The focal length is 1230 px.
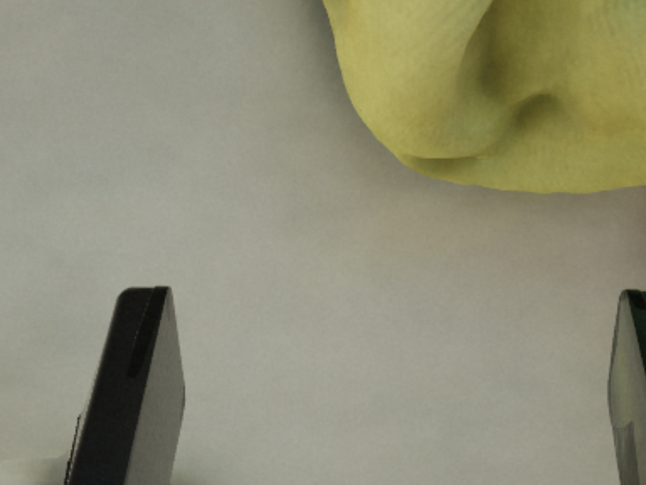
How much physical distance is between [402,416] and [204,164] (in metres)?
0.10

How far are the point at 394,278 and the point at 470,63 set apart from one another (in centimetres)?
8.6

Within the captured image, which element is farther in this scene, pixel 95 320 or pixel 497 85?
pixel 95 320

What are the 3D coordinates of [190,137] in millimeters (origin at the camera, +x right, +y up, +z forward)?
(-32, 25, 300)

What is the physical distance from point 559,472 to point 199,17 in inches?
7.01

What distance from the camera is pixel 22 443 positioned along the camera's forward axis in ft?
1.21

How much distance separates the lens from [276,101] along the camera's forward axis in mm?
293

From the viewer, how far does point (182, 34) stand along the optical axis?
284 mm

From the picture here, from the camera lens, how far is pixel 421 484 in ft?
1.22

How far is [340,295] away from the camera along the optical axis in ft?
1.08

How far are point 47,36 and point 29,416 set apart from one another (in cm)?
12.6

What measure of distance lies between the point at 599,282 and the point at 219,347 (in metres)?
0.10

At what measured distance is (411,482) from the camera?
37.2 cm

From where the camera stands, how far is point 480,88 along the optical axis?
26.0cm

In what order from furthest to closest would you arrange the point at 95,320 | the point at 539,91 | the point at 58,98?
the point at 95,320
the point at 58,98
the point at 539,91

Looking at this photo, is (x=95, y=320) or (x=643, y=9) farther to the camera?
(x=95, y=320)

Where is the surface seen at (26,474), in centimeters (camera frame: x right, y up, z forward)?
(-3.2, -2.5, 13.3)

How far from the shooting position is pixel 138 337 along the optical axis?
146mm

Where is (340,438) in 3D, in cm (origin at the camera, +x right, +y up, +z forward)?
(0.5, -5.8, 36.2)

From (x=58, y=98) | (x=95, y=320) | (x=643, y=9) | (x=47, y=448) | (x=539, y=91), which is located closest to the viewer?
(x=643, y=9)

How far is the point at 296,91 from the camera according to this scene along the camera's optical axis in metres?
0.29
